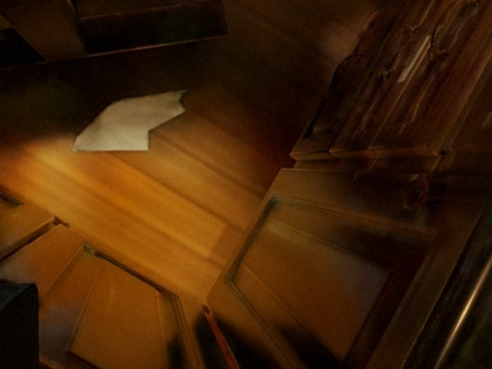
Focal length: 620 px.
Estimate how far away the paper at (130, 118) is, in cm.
130.1
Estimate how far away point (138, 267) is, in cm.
125.1
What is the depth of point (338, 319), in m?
0.59
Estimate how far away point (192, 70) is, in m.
1.29
